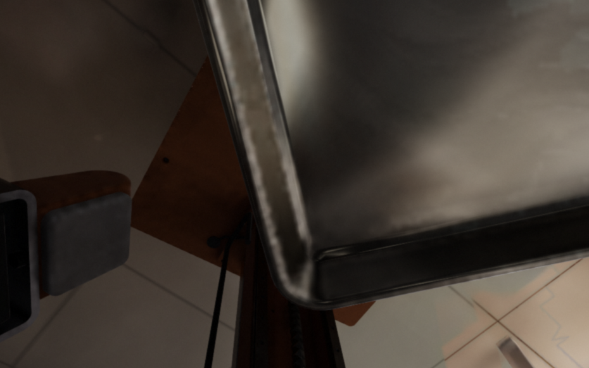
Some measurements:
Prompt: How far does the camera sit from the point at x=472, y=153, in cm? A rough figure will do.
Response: 21 cm.

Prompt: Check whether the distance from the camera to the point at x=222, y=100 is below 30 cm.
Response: Yes.

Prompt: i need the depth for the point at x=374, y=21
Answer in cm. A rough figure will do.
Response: 18 cm.

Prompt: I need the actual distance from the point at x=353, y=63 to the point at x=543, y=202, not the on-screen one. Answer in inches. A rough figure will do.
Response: 6 in.

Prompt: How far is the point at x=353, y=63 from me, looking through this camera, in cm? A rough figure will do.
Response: 19 cm.

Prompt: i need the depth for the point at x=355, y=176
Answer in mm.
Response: 211 mm.

